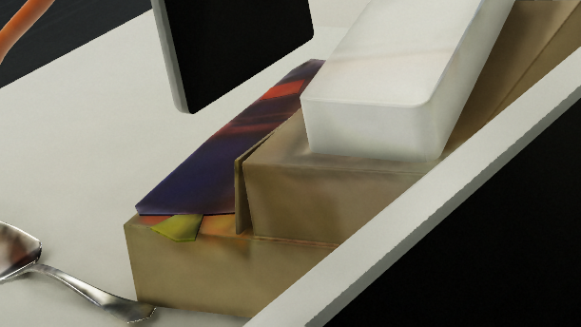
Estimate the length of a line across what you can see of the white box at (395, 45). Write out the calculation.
Actual size ≈ 7.9 cm
Edges: (352, 24), (475, 84)
Size in pixels = sqrt((475 - 352)^2 + (84 - 24)^2) = 137 px
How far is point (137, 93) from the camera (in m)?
1.11
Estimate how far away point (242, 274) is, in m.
0.74
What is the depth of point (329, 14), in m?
1.21
